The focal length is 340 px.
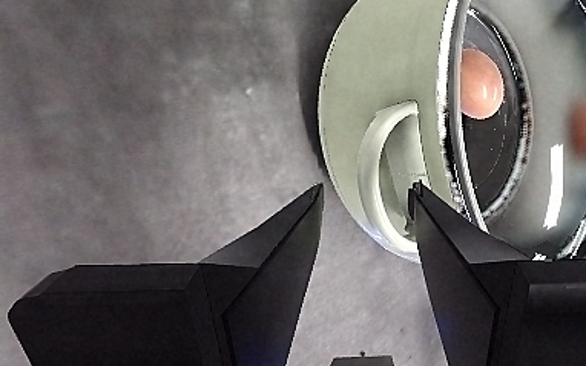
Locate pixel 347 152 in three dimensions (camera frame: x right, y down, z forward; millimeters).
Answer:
(36, -20, 204)

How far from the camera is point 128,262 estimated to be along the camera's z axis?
23.1 cm

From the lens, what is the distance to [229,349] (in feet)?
0.253

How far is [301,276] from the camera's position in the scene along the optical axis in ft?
0.364

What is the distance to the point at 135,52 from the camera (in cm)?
21.4

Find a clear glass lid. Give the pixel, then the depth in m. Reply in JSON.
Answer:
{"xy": [528, 51], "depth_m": 0.126}

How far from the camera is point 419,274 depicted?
31.9cm

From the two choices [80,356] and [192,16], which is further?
[192,16]

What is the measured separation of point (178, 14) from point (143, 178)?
0.099m

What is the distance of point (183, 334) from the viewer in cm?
6.5

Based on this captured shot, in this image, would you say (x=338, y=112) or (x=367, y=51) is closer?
(x=367, y=51)

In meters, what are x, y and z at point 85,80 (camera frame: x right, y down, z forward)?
(-0.101, -0.058, 0.209)

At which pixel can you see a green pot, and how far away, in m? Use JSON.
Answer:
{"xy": [378, 39], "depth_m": 0.172}

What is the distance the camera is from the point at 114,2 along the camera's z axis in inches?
8.14

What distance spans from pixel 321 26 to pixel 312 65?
0.032 m

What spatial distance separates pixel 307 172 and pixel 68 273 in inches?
7.95

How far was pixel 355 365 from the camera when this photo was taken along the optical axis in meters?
0.058

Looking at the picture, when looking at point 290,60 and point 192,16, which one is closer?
point 192,16

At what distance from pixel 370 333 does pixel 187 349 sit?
26.9cm
